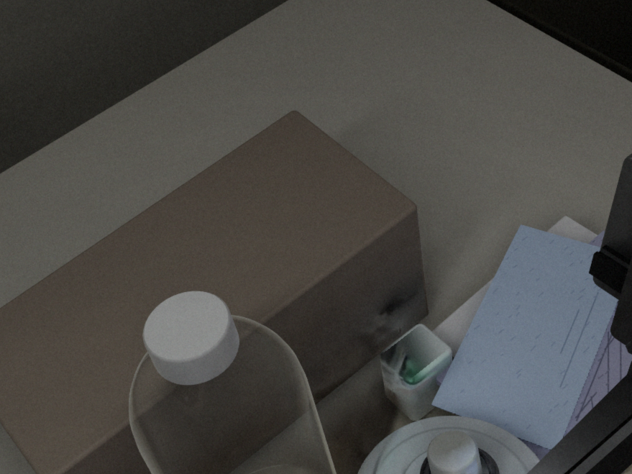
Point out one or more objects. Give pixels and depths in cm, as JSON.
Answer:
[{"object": "small white container", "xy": [428, 359], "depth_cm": 44.7}]

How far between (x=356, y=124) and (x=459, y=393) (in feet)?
0.688

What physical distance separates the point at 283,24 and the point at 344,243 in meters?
0.273

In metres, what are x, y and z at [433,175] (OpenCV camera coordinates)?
(0.065, -0.034, 0.565)

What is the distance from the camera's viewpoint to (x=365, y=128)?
59.7 cm

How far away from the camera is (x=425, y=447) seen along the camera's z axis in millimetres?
405

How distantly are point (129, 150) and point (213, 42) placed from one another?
324 mm

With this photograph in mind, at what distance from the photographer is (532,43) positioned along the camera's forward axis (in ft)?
2.052

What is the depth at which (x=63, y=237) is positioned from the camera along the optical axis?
1.876ft

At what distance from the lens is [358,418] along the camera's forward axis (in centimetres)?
47.3

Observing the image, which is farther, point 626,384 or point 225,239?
point 225,239

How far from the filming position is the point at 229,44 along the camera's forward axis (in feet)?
2.177

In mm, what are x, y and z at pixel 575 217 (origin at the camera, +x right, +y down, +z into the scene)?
(135, -10, 533)

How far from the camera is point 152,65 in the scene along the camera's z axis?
34.65 inches

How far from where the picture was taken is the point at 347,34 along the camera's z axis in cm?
65.5

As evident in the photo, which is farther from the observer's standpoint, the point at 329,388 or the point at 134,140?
the point at 134,140

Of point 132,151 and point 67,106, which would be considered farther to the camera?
point 67,106

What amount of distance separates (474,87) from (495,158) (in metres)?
0.060
